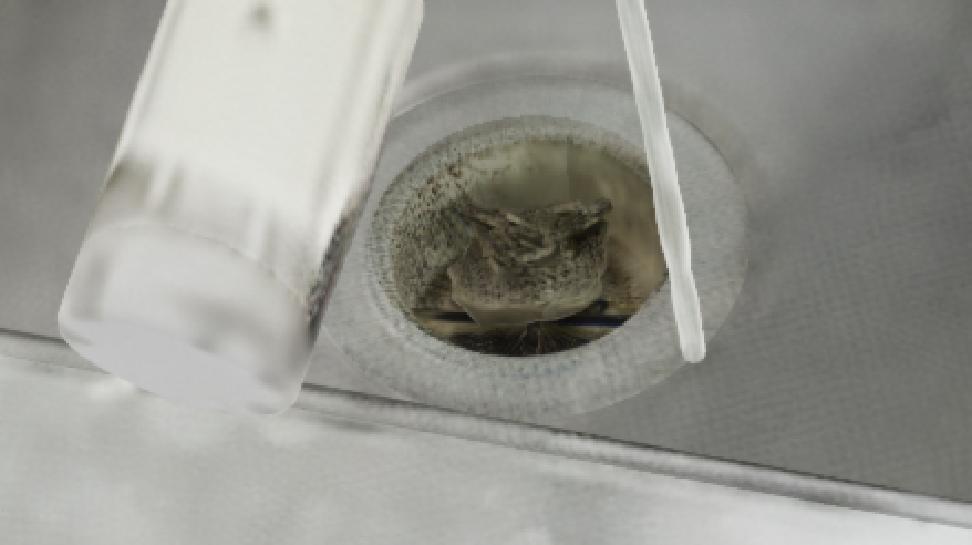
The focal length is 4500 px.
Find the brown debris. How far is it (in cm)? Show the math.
Pixel: (532, 247)
Edges: (449, 267), (606, 259)
Size in the image = √((606 − 449)² + (267 − 259)²) = 157 px
Actual size ≈ 3.4 cm
Depth = focal length × actual size / size in the image = 4500 × 3.4 / 157 = 97.5 cm
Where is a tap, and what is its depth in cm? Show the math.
Pixel: (260, 251)
Edges: (117, 138), (360, 221)
Size in the image = √((360 − 117)² + (221 − 138)²) = 257 px
Actual size ≈ 3.3 cm
Depth = focal length × actual size / size in the image = 4500 × 3.3 / 257 = 57.8 cm
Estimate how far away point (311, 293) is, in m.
0.568
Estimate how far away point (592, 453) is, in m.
0.778
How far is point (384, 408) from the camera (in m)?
0.789
